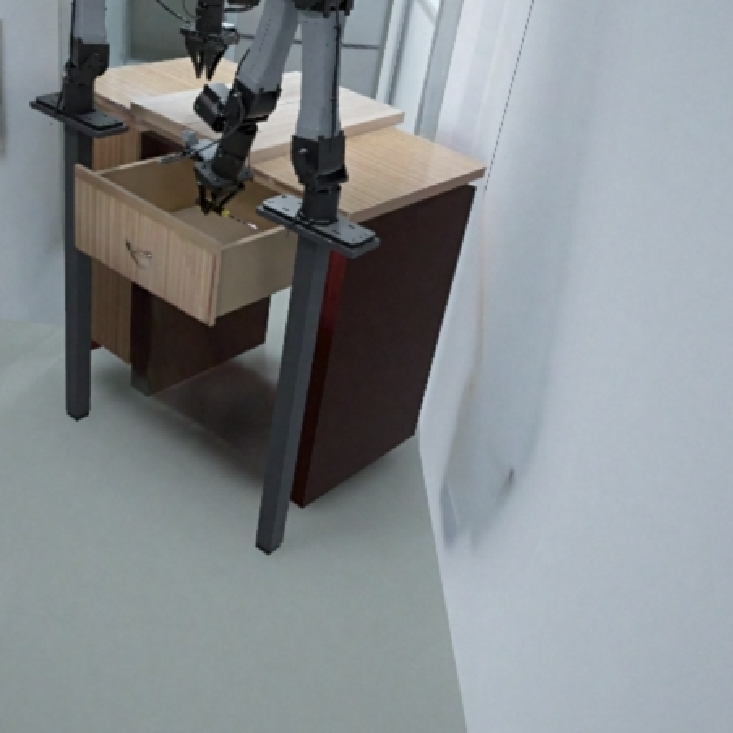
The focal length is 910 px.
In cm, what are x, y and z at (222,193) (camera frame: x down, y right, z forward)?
(-31.4, -26.0, 164.0)

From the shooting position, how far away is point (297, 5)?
1379 millimetres

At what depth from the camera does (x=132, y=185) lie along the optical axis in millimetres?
1825

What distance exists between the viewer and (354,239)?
149.2 cm

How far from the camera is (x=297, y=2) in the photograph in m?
1.361

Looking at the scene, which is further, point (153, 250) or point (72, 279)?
point (72, 279)

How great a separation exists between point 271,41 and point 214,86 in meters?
0.181

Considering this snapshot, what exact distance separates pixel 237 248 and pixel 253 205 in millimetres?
381

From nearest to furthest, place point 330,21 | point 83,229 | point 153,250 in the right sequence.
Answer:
point 330,21, point 153,250, point 83,229

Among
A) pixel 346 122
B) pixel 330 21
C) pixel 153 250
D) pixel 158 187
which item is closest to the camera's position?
pixel 330 21

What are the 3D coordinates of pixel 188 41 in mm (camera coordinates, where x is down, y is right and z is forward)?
(-665, -362, 1836)

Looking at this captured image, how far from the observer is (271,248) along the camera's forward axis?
1.670 meters

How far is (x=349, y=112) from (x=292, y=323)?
667 mm

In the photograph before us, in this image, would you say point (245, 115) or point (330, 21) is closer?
point (330, 21)

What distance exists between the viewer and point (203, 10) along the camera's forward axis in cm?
180.2

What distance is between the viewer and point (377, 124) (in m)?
2.073

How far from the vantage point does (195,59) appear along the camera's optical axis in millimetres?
1861

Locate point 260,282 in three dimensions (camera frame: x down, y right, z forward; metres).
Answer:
(-0.156, -0.198, 1.691)

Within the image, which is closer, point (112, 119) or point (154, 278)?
point (154, 278)

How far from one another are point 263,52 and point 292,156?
176mm

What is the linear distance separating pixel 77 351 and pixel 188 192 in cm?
46.1

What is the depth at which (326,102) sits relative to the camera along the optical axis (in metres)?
1.432

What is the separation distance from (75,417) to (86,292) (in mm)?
346
